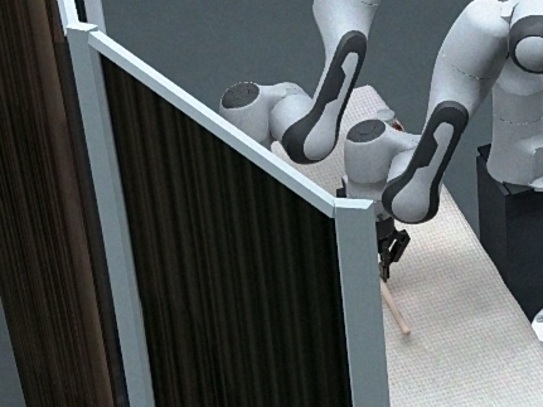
Q: From the camera's point of view, is the point at 126,149 or the point at 500,350 farther away?
A: The farther one is the point at 500,350.
Q: From the camera's point of view, is the point at 107,134 or the point at 29,229 farther away?
A: The farther one is the point at 29,229.
Q: What's the range from the camera to the point at 296,134?
A: Estimated at 4.02 m.
Q: I want to know how far the point at 512,119 is from the camera.
A: Around 4.34 m.
Q: From where this photo was taken, how far away is the point at 527,296?
A: It's about 4.58 m away.
Q: distance the point at 512,119 and the point at 500,350
A: I get 0.52 m.
Q: How far does the point at 296,134 sit from the point at 29,229?
A: About 0.57 m, straight-line.
Q: I need the actual distance from the point at 107,134 to the point at 126,149, not the on-screen one.
A: That's roughly 0.04 m.
